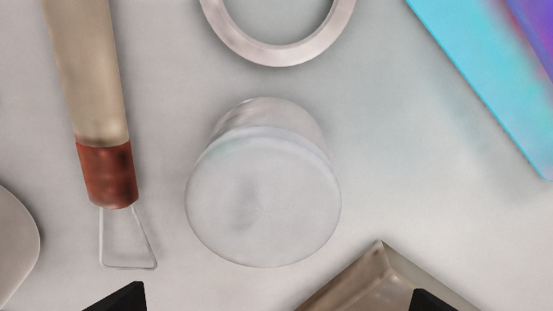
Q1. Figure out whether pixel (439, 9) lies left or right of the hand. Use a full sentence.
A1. Pixel (439, 9) lies to the gripper's right.

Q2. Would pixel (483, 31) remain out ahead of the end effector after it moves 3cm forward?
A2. Yes

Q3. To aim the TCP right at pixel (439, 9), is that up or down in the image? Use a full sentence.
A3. Per the wrist feed, pointing the jaws at pixel (439, 9) needs a move up.

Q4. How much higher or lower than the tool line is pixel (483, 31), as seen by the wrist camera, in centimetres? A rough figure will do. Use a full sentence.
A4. On the wrist cam picture, pixel (483, 31) is away from where the fingers aim, vertically, by 8cm up.

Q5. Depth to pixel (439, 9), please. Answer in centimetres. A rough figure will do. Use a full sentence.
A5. The photo places pixel (439, 9) at a depth of 14cm.

